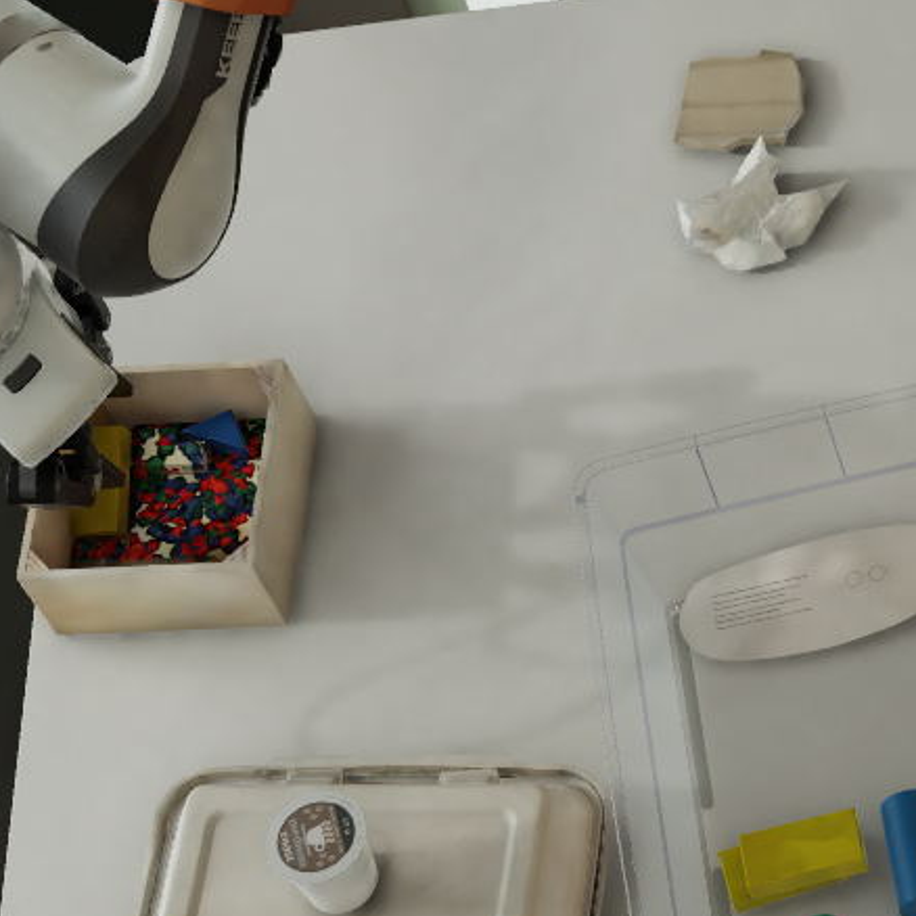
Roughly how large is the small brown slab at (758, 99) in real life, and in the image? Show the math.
Physical size: about 7.0 cm
Opposite edges: (679, 109), (802, 94)
Apparent size = sqrt((802 - 679)^2 + (109 - 94)^2) = 124 px
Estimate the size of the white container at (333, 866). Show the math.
Physical size: about 6.1 cm
Opposite edges: (306, 795), (333, 913)
Apparent size = sqrt((333 - 306)^2 + (913 - 795)^2) = 121 px
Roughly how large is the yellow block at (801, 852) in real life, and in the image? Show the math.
Physical size: about 6.1 cm
Opposite edges: (743, 867), (863, 838)
Apparent size = sqrt((863 - 743)^2 + (867 - 838)^2) = 123 px
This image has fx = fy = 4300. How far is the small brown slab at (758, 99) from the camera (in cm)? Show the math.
Distance from the camera = focal length * physical size / apparent size = 4300 * 7.0 / 124 = 242.7 cm
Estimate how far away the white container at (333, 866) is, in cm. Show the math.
Distance from the camera = focal length * physical size / apparent size = 4300 * 6.1 / 121 = 216.8 cm
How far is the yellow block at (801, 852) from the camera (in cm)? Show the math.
Distance from the camera = focal length * physical size / apparent size = 4300 * 6.1 / 123 = 213.3 cm
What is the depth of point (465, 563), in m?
2.293
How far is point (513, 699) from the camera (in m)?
2.242
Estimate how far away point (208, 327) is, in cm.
241.6
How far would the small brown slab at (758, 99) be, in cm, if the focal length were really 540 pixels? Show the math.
Distance from the camera = focal length * physical size / apparent size = 540 * 7.0 / 124 = 30.5 cm
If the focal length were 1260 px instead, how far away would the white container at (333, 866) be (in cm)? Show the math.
Distance from the camera = focal length * physical size / apparent size = 1260 * 6.1 / 121 = 63.5 cm
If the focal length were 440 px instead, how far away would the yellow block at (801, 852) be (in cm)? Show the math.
Distance from the camera = focal length * physical size / apparent size = 440 * 6.1 / 123 = 21.8 cm
